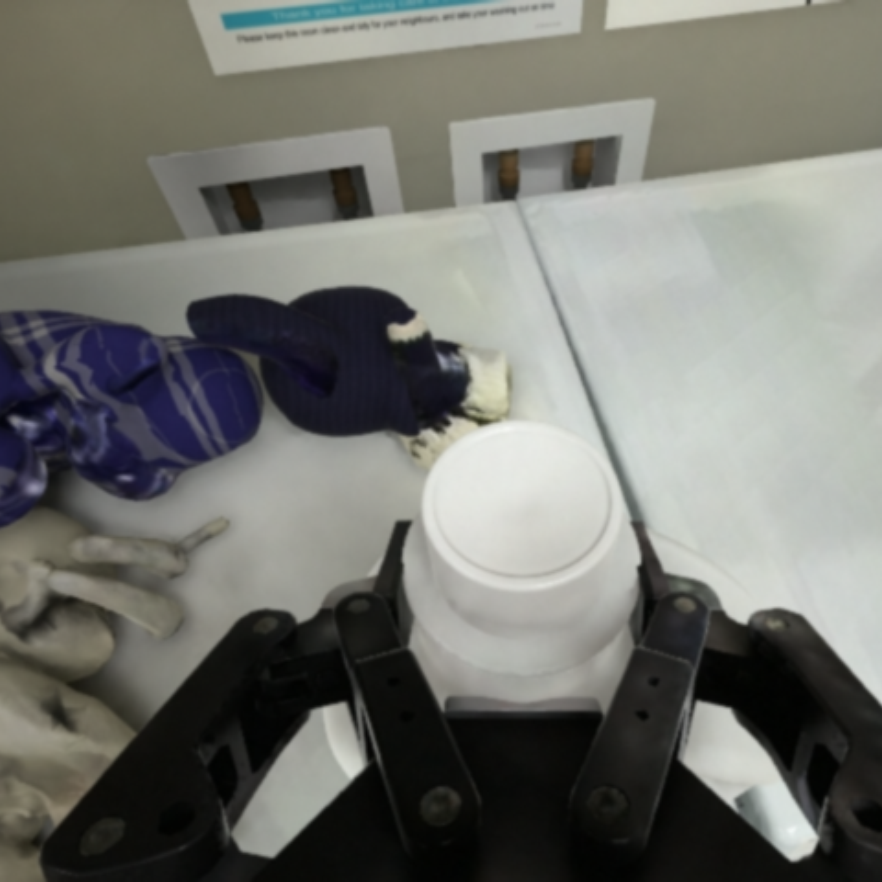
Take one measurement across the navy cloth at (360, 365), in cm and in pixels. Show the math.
Real size: about 24.9 cm
Edge pixels: (187, 310), (508, 412)
Size in the image = sqrt((508 - 187)^2 + (412 - 310)^2) = 337 px
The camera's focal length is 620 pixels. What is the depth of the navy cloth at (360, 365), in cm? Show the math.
Depth = focal length * real size / size in the image = 620 * 24.9 / 337 = 45.8 cm
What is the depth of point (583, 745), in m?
0.110
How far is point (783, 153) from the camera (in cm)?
92.9
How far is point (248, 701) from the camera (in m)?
0.138
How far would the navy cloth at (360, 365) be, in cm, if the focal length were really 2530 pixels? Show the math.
Depth = focal length * real size / size in the image = 2530 * 24.9 / 337 = 186.9 cm
